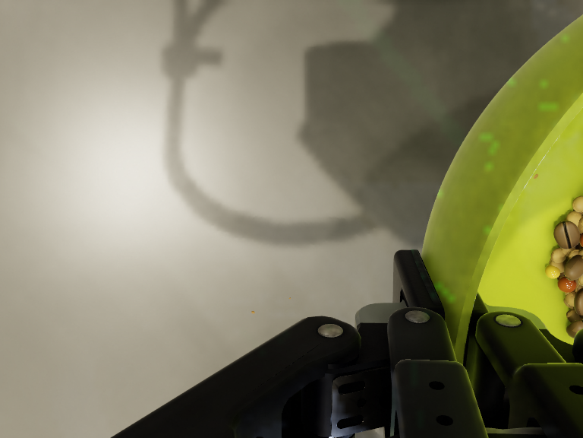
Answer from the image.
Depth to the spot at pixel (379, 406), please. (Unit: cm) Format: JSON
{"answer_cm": 12.1}
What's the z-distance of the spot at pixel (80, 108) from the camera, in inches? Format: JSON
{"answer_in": 9.6}
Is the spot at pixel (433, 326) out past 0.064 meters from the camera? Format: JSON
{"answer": true}
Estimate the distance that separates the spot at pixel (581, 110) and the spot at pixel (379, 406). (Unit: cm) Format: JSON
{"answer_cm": 14.1}
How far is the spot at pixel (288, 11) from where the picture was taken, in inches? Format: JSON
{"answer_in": 9.3}
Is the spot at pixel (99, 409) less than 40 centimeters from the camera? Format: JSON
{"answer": true}
